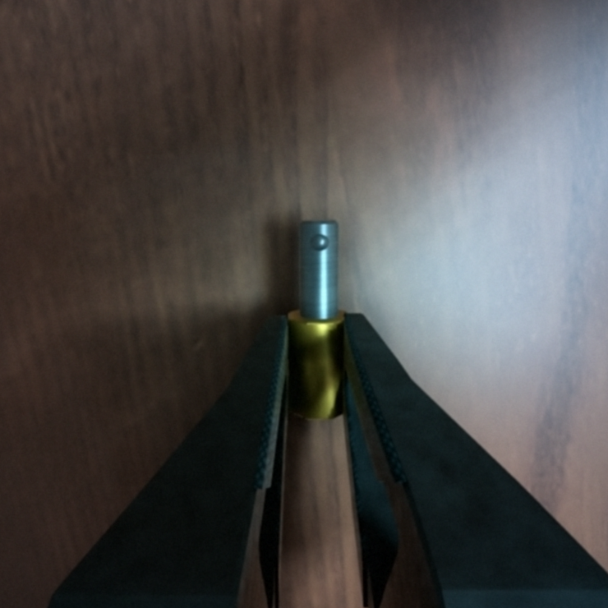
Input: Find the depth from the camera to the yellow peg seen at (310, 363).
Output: 11.6 centimeters
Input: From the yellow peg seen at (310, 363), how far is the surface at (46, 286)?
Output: 8.1 centimeters
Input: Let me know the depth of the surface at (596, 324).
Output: 14.3 centimeters
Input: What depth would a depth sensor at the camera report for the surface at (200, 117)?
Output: 12.9 centimeters
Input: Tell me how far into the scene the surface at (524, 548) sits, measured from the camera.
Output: 5.5 centimeters
